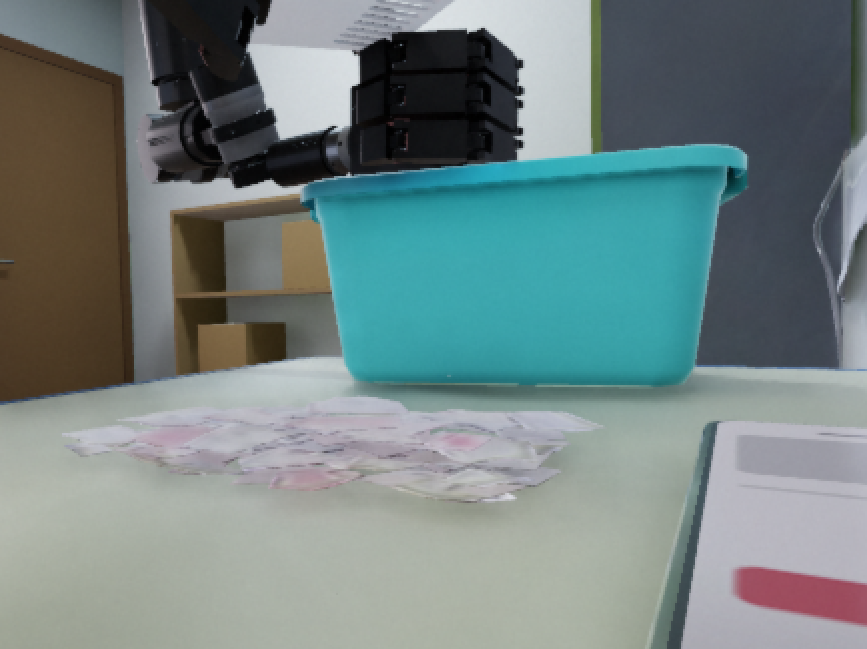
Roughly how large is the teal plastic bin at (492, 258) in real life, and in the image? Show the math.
Real size ≈ 17.9 cm
Edge pixels: (331, 297), (710, 262)
Size in the image = sqrt((710 - 331)^2 + (297 - 262)^2) = 381 px
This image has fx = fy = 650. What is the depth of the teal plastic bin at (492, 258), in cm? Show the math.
Distance = focal length * real size / size in the image = 650 * 17.9 / 381 = 30.5 cm
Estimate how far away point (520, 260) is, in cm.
31.1
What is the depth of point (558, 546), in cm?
11.8
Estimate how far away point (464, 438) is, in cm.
16.7
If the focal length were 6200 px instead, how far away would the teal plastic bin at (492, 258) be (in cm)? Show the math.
Distance = focal length * real size / size in the image = 6200 * 17.9 / 381 = 291.3 cm
